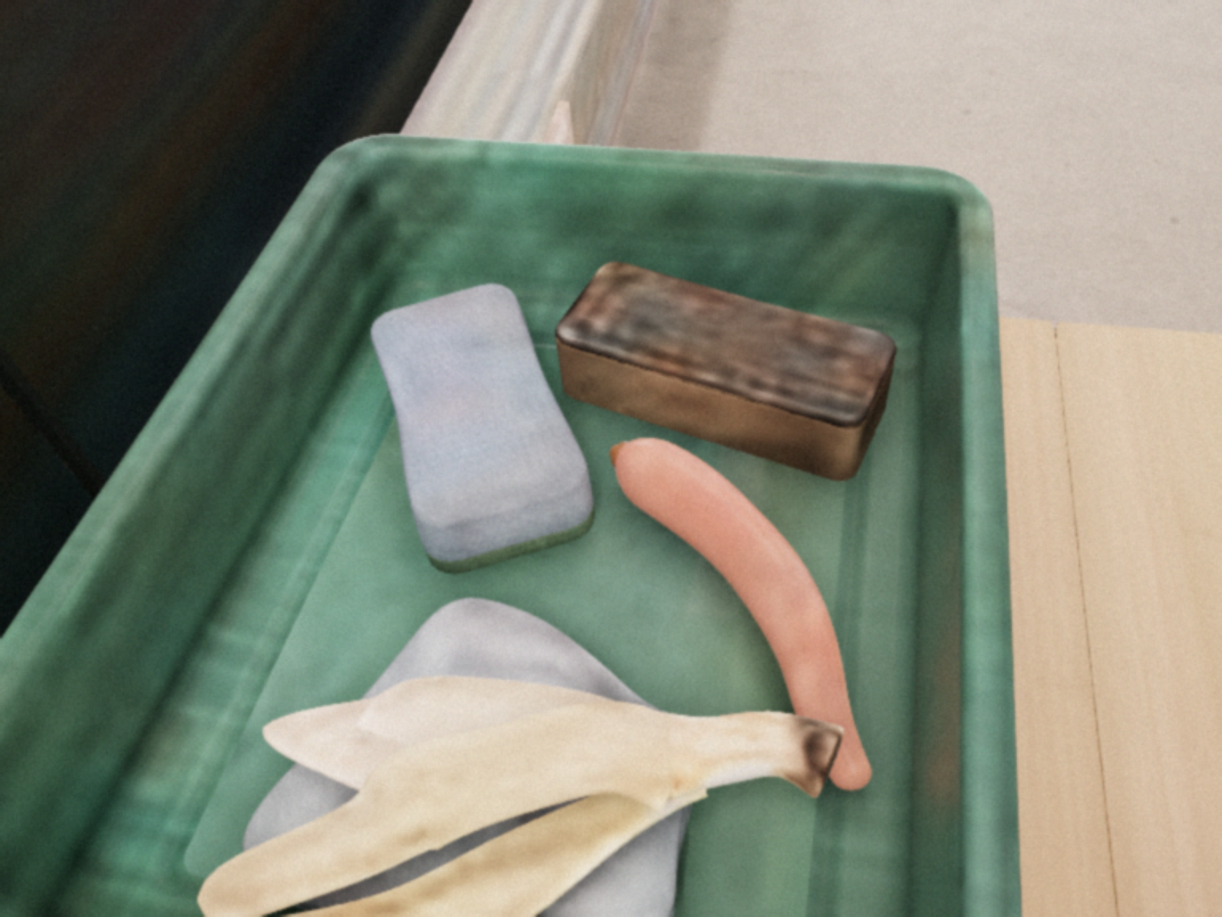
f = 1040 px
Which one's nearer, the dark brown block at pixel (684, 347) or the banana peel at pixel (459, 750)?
The banana peel is closer to the camera.
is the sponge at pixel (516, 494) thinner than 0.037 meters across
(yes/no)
no
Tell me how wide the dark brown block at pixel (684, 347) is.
Around 0.058 meters, I'd say.
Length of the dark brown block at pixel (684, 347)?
Roughly 0.126 meters.
